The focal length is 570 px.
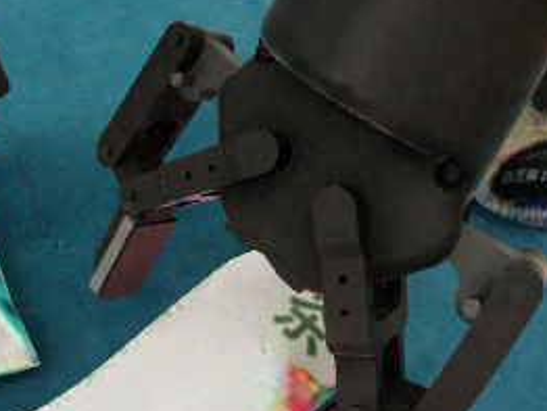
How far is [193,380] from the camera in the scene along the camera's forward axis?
6.90 inches

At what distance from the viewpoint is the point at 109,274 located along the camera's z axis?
0.196m

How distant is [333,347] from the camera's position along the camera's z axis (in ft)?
0.485

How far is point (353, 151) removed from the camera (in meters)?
0.147

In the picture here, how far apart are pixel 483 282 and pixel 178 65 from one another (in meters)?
0.111

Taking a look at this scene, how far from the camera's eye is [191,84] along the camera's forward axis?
177mm

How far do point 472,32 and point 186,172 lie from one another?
0.303ft

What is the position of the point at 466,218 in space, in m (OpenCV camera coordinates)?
(0.052, 0.005, 0.149)

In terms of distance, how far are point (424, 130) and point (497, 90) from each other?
2.0 centimetres

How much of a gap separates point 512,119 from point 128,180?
122mm

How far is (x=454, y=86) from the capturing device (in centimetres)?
11.5

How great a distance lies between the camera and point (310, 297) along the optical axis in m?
0.197

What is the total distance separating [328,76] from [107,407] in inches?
4.80

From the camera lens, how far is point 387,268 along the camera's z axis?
0.145 meters

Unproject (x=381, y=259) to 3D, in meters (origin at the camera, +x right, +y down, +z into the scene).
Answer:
(0.028, 0.014, 0.145)

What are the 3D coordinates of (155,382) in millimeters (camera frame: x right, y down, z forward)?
(-36, 58, 174)

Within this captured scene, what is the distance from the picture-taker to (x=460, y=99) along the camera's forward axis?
0.384 feet
